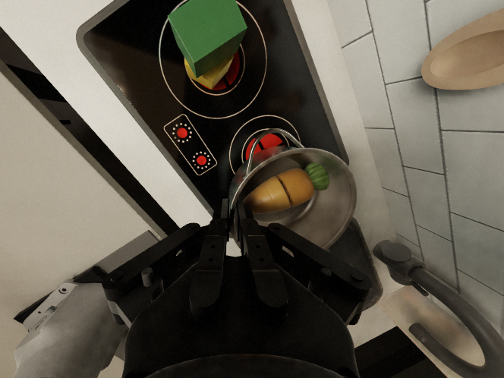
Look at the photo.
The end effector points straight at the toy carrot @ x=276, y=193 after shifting 4 centimetres right and 1 centimetre up.
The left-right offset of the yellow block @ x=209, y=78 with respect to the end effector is 2 centimetres left.
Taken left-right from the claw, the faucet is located 24 centimetres right.
